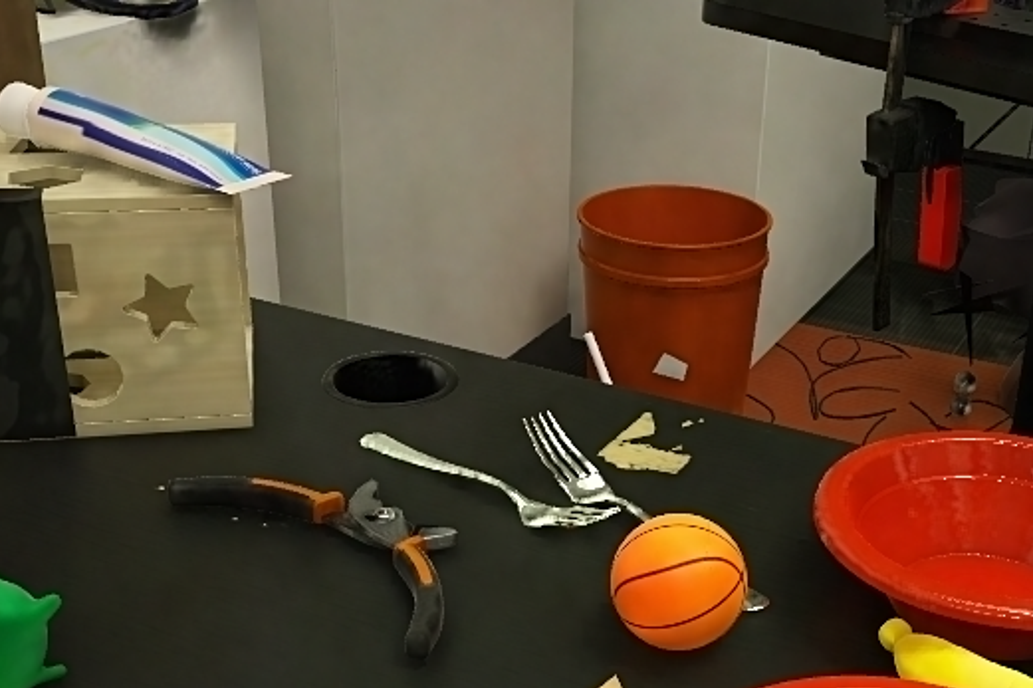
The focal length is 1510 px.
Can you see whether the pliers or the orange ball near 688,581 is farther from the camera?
the pliers

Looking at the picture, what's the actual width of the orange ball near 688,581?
6.1 centimeters

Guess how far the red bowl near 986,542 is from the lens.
77.5 centimeters

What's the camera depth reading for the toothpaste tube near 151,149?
80.5 centimeters

